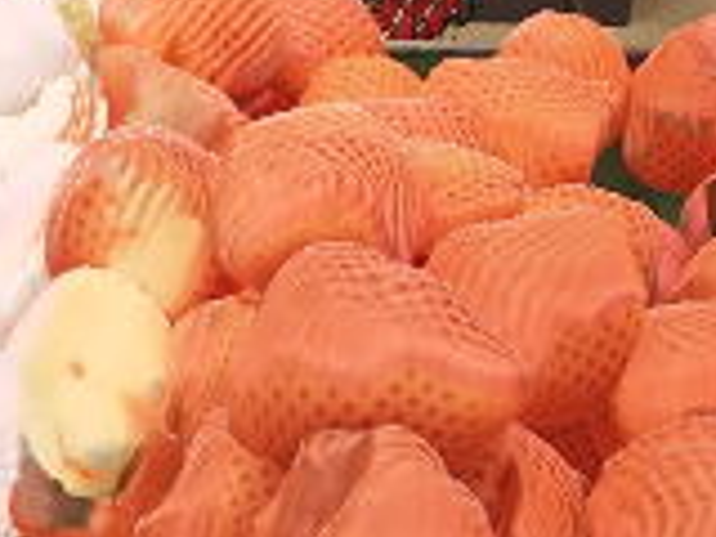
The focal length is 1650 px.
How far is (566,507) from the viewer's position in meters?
0.65

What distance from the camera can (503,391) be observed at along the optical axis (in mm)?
604

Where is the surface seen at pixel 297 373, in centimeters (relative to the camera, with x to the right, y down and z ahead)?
(-2.2, 3.9, 60.4)

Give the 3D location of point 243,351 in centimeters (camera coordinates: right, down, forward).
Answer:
(-4.4, 3.2, 63.1)

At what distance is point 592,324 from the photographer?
69.4 centimetres

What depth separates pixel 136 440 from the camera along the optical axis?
0.69 m

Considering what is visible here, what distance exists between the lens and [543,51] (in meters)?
0.98

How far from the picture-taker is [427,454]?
1.874 feet

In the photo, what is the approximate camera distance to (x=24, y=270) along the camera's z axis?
2.523 ft

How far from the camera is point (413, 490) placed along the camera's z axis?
552 millimetres

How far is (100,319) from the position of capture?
0.70 metres

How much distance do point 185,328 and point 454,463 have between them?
0.486 ft

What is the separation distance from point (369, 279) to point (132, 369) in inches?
4.97

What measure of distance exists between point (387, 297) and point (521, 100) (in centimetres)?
31.1

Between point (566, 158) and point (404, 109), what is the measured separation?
0.305 feet

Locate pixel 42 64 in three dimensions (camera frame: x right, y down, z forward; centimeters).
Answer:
(-17.6, -11.4, 91.4)
